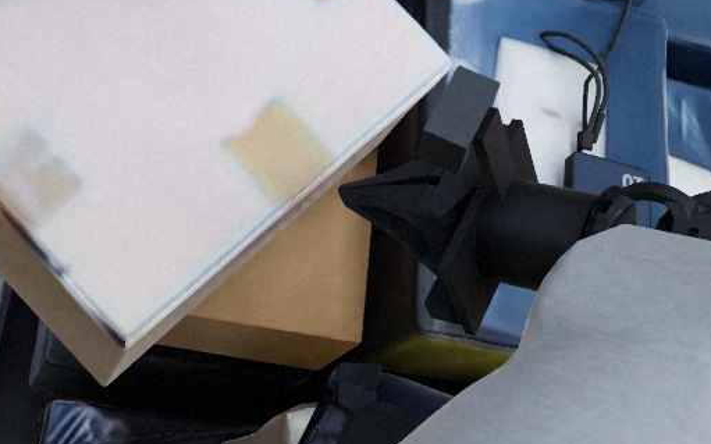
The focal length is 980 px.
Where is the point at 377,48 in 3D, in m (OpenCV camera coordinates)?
(0.015, -0.120, 0.673)

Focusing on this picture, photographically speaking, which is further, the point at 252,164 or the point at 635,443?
the point at 252,164

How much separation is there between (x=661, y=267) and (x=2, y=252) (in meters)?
0.424

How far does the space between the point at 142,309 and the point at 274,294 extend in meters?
0.206

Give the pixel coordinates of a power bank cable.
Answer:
[592, 127]

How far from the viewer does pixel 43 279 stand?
1.934ft

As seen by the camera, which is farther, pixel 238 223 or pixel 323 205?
pixel 323 205

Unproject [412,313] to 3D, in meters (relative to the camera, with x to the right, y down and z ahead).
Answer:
(0.042, 0.068, 0.728)

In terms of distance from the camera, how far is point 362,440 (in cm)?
60.1

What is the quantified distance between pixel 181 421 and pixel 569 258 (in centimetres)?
65.0

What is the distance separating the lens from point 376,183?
55.6 centimetres

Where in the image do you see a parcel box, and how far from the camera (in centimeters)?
[235, 60], 63.7 centimeters

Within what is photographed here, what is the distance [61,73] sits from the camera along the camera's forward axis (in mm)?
591

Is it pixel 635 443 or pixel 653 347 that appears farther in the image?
pixel 653 347

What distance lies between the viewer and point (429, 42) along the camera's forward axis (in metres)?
0.690

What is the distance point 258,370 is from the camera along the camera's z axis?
0.864 m

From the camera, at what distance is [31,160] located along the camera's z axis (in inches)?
22.28

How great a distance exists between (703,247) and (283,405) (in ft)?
2.286

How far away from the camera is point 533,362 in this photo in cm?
31.3
